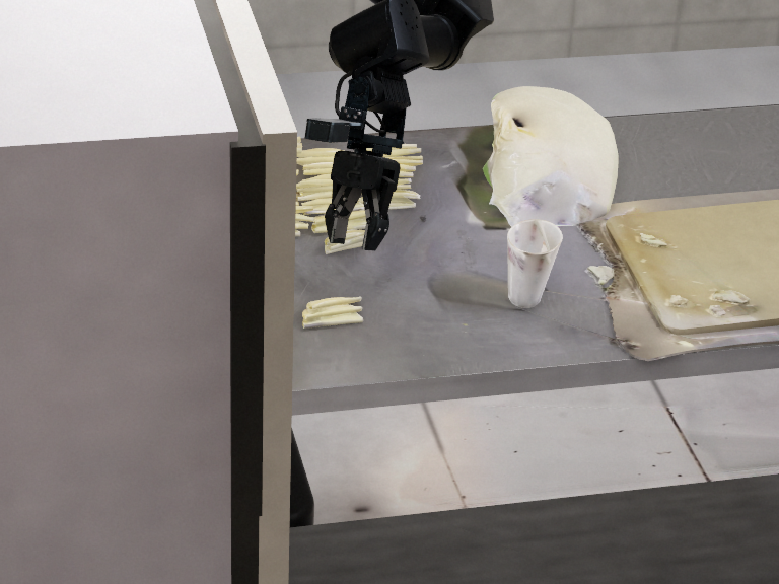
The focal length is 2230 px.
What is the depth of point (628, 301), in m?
3.175
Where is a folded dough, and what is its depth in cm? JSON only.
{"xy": [321, 313], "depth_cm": 308.7}
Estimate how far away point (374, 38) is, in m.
3.103
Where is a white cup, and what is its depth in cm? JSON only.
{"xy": [542, 235], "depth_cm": 315.7}
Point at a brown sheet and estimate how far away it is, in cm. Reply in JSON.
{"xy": [639, 325], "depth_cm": 312.4}
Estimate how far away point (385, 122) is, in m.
3.179
